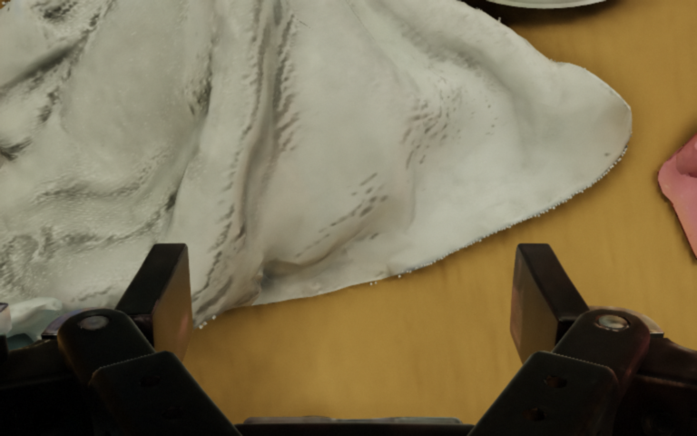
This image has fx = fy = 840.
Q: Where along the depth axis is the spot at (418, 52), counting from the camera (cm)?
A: 32.9 cm or so.
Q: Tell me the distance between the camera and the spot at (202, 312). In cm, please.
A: 29.8 cm from the camera.
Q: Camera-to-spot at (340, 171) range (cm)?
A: The spot at (340, 171) sits about 31.2 cm away.
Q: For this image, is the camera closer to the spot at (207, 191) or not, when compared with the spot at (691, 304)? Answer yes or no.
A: yes
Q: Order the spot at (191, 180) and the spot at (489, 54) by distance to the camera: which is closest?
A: The spot at (191, 180) is closer.
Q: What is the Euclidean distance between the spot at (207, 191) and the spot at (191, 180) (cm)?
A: About 0.7 cm, straight-line.
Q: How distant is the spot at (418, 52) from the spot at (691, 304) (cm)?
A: ~16.2 cm
